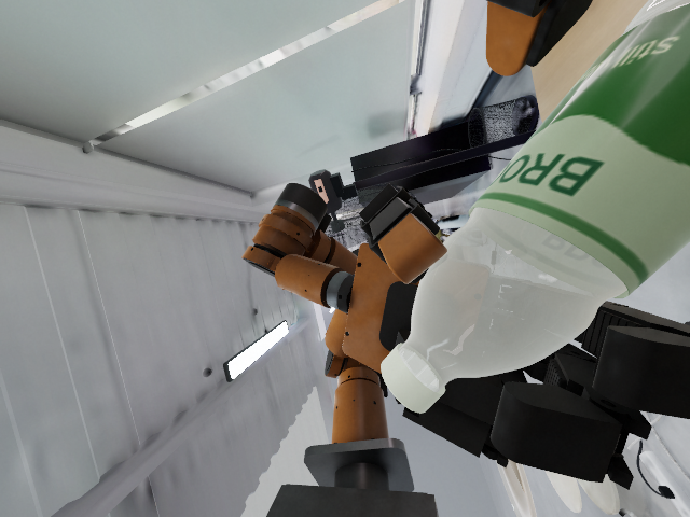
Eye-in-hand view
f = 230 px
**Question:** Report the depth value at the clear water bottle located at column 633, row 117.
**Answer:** around 6.8cm

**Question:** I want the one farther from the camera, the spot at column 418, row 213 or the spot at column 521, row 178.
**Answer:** the spot at column 418, row 213

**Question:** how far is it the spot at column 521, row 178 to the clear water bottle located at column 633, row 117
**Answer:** around 2.9cm

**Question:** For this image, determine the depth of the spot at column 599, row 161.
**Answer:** around 7.0cm

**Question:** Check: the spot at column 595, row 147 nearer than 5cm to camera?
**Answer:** no

